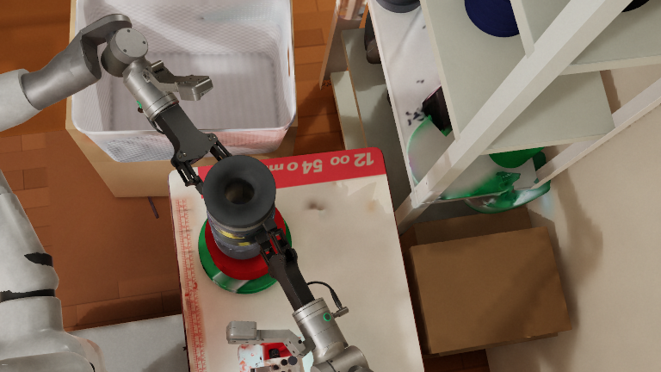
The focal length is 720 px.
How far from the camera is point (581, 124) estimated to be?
1.417 m

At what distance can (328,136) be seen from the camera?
8.646 feet

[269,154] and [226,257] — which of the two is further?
[269,154]

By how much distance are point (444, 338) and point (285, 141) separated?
699 millimetres

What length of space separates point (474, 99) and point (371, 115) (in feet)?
2.814

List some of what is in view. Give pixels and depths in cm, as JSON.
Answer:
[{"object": "black tape roll", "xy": [229, 189], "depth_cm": 117.5}, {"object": "carton", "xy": [503, 294], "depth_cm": 174.4}]

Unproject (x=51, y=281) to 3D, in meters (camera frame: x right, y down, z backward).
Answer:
(-0.450, 0.153, -1.157)

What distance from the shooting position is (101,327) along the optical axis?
2.123m

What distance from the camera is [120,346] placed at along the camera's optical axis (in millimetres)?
2107

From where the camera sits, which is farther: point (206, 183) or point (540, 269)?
point (540, 269)

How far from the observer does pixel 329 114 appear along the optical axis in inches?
104.69

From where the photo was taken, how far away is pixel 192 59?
6.267 ft

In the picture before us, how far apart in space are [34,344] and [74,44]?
47.8 centimetres

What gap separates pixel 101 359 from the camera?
1.232 metres

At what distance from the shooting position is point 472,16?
56.59 inches

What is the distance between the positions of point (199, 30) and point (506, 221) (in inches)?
37.63

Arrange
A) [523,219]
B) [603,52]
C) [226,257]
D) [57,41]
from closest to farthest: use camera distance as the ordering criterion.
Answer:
[603,52] → [226,257] → [523,219] → [57,41]

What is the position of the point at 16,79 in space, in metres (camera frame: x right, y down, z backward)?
(-0.511, -0.173, -1.168)
